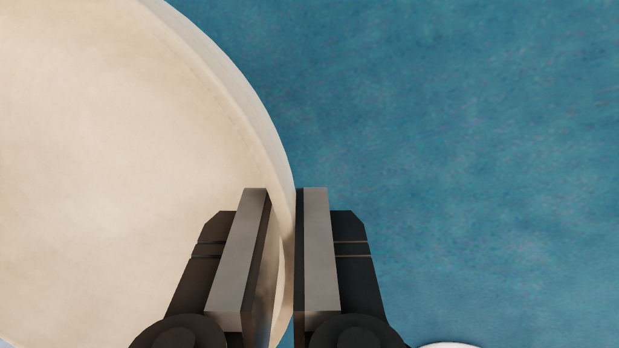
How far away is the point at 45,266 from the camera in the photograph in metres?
0.132

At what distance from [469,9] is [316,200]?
0.122 meters

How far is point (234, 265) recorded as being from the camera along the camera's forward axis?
0.204 ft

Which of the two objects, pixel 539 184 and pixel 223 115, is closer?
pixel 223 115

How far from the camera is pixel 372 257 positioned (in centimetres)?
22.4

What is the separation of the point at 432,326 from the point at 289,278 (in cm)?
18.9

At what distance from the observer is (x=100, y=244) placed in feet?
0.458

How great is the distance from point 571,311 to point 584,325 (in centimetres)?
1.1

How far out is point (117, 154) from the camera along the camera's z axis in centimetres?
13.4

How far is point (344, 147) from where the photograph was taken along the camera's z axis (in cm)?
19.8

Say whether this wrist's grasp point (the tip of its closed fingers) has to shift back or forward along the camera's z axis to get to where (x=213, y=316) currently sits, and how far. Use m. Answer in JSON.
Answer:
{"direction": "back", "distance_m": 0.031}

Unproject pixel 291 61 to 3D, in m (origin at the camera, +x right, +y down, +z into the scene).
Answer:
(-0.008, -0.053, 0.186)

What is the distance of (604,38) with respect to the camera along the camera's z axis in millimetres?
149

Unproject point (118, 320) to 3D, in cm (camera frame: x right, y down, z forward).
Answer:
(-6.3, 4.8, 13.0)

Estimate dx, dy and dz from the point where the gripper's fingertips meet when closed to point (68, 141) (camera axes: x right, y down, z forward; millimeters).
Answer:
(-76, -26, 47)

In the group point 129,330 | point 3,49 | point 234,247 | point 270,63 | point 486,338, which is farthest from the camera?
point 486,338

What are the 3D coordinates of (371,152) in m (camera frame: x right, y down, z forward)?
(0.031, -0.011, 0.195)

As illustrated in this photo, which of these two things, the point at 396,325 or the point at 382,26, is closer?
the point at 382,26

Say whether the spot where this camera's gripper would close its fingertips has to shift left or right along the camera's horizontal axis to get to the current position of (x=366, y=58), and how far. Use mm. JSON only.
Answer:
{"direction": "right", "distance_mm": 30}

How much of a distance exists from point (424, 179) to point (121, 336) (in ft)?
0.472

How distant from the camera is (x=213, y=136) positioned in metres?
0.120

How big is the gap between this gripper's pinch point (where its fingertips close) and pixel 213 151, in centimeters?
5.0

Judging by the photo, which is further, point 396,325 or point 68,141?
point 396,325

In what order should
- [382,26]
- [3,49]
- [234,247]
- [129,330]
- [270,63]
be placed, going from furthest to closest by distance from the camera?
[270,63] → [382,26] → [129,330] → [3,49] → [234,247]

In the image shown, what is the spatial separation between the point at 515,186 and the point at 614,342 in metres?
0.106

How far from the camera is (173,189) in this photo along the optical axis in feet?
0.442

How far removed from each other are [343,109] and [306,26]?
0.136 ft
